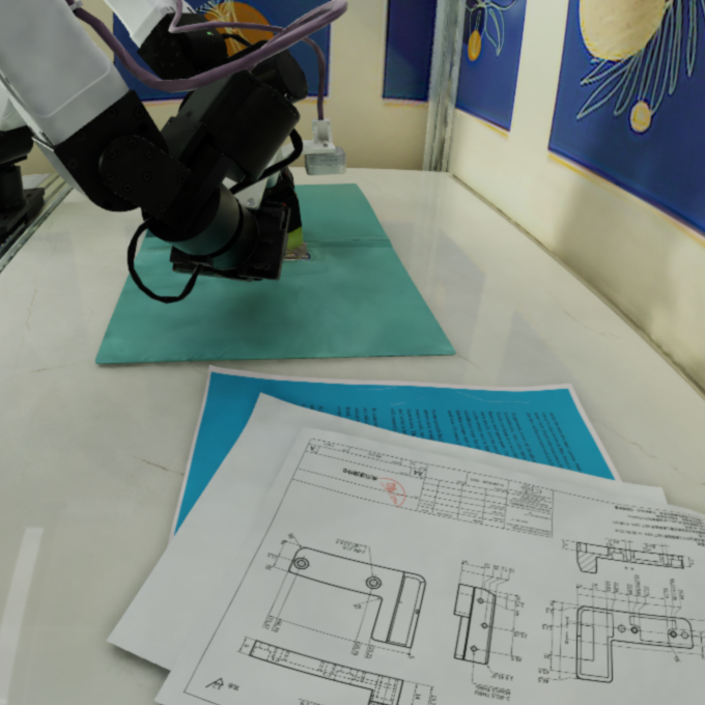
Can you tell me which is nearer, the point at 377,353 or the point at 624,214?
the point at 377,353

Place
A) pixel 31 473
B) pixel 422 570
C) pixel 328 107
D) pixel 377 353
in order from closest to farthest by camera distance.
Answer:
pixel 422 570 < pixel 31 473 < pixel 377 353 < pixel 328 107

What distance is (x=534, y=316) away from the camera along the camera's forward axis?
56.9 cm

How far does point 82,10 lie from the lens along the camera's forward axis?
25.6cm

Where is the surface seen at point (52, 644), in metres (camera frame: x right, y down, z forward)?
(-0.147, 0.144, 0.224)

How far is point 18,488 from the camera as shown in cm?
30.8

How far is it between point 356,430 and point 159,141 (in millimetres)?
227

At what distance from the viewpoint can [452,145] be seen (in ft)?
3.568

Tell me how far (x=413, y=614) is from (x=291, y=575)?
0.067 metres

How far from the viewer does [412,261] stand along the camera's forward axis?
26.12 inches

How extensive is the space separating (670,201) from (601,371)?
0.206 meters

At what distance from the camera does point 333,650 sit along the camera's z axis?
24.2 cm

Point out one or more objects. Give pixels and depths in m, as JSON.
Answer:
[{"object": "blue sheet", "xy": [504, 422], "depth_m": 0.410}, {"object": "white printed paper sheet", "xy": [322, 638], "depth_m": 0.248}]

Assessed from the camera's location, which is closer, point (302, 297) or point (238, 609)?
point (238, 609)

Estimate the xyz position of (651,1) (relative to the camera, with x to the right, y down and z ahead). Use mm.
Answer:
(334, -388, 479)

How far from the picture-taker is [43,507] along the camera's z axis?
29.9 centimetres

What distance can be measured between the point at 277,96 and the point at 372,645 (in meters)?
0.334

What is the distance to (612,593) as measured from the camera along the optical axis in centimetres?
27.5
